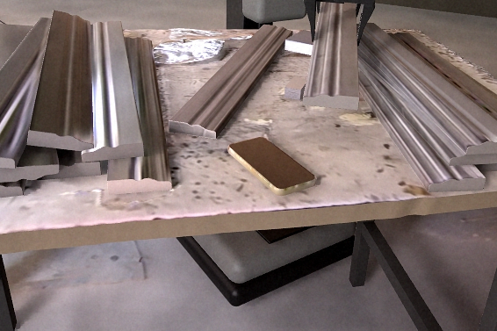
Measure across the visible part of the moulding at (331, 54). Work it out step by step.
Physical span ≈ 8.1 cm
Opposite edges: (311, 52), (358, 57)
Span in the image = √((358 - 311)² + (57 - 52)²) = 47 px
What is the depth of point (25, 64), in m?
0.848
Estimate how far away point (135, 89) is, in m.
0.897
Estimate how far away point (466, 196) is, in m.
0.712
